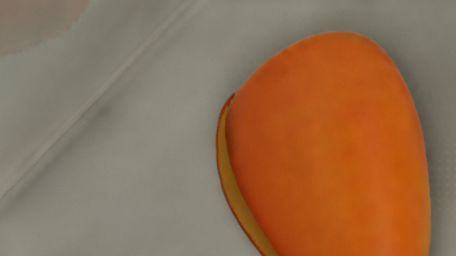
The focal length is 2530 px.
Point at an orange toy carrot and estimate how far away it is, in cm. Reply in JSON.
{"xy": [328, 138], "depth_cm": 52.3}
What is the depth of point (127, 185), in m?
0.54
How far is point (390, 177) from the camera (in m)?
0.52
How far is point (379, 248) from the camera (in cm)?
51.5
